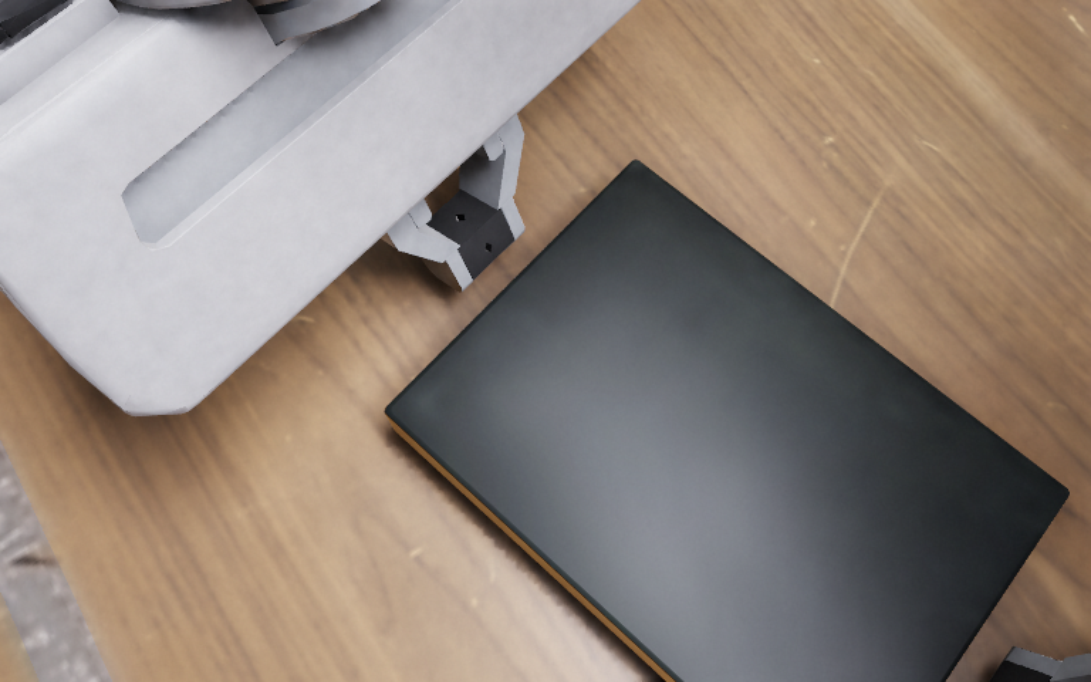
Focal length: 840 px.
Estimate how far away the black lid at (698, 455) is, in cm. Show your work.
True span ~ 16.0 cm
Edge pixels: (493, 298), (961, 657)
Span in the image = sqrt((961 - 493)**2 + (657 - 298)**2) = 590 px
Depth = focal length * true span / span in the image = 840 * 16.0 / 590 = 22.8 cm
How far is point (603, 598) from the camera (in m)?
0.222
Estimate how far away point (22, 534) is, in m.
0.243
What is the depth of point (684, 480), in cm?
23.3
